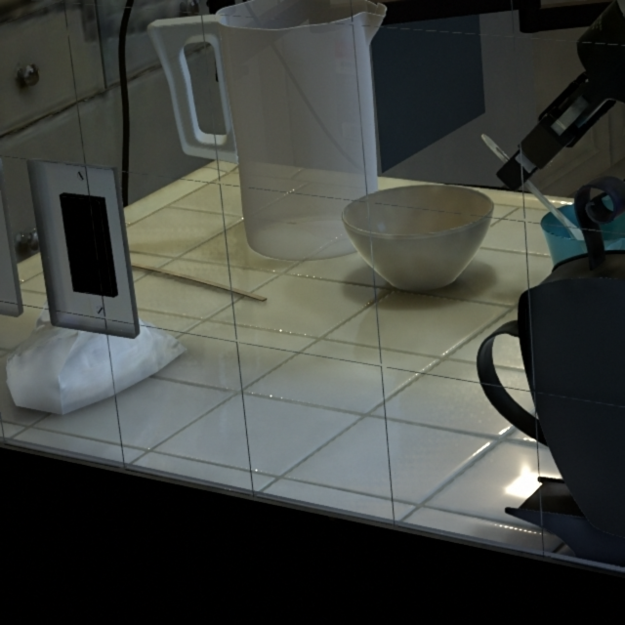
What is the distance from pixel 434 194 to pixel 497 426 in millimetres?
369

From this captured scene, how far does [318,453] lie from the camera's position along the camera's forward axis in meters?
1.628

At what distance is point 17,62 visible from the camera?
321.2 cm

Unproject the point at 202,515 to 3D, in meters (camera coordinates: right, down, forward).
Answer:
(-0.076, 0.139, 1.605)

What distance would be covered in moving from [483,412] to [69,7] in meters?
1.763

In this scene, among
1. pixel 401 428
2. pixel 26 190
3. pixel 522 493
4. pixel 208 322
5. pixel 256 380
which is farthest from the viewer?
pixel 26 190

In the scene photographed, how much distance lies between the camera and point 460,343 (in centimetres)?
179.4

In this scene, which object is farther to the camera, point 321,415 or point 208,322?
point 208,322

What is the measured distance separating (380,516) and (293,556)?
0.078m

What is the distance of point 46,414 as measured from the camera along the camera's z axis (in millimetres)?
1736

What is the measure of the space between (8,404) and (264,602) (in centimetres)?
26.4

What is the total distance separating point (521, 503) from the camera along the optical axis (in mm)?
1527

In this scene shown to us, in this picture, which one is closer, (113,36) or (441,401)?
(441,401)

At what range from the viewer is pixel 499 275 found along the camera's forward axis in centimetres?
192.2

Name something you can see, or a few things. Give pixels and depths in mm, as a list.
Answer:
- white plastic spoon (529, 186): 1842 mm
- wooden skewer (185, 275): 1977 mm

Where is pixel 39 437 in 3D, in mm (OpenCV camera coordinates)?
(-198, 91, 1696)

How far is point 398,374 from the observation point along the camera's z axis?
1.747m

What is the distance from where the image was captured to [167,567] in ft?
5.525
